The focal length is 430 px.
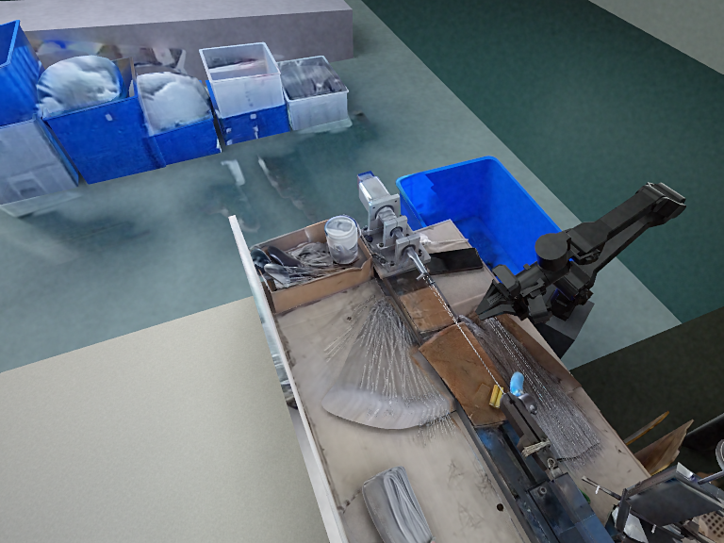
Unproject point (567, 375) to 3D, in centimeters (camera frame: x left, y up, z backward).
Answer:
(-48.2, -24.5, -102.1)

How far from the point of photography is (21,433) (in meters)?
0.95

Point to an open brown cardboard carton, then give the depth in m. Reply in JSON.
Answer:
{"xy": [356, 277], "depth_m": 1.149}

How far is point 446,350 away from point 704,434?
3.752 ft

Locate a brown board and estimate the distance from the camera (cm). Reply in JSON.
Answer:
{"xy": [474, 389], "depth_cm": 94.8}

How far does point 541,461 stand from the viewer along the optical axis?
76.1 cm

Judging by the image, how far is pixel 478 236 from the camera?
185.7cm

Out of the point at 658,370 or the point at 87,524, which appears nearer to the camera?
the point at 87,524

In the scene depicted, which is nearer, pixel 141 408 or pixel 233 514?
pixel 233 514

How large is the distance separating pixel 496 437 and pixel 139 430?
0.77 m

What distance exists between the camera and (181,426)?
0.95 metres

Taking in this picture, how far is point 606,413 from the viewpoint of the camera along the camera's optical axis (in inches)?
65.29

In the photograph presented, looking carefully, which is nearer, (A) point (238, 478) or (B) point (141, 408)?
(A) point (238, 478)

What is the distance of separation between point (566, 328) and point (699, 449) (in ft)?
3.14

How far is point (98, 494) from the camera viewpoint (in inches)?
34.29

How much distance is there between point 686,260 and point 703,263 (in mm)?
76

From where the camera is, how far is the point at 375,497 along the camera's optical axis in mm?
807

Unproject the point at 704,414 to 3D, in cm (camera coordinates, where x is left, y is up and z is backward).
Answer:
(-130.6, -54.4, -165.6)

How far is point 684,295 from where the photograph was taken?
6.559 feet
